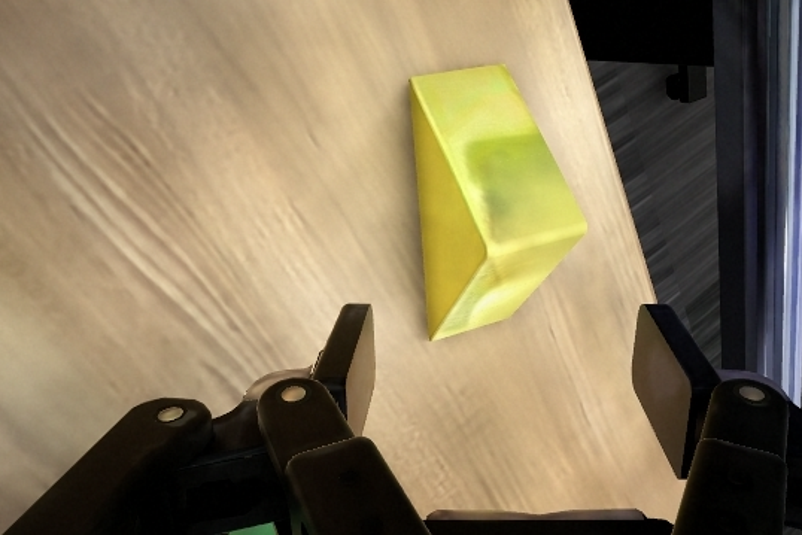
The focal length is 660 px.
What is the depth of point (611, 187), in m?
0.29
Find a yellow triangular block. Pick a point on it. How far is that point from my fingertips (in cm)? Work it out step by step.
Where the fingertips would meet: pixel (503, 329), depth: about 16.3 cm
Yellow triangular block: pixel (521, 198), depth: about 21.7 cm
Ahead = object depth - fingertip depth = 21.7 - 16.3 = 5.4 cm
Right of the fingertips: about 0.9 cm
Down from the fingertips: about -3.8 cm
Straight-line distance = sqrt(ahead^2 + right^2 + down^2) = sqrt(5.4^2 + 0.9^2 + (-3.8)^2) = 6.7 cm
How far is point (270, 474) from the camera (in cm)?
10.9
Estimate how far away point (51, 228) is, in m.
0.19
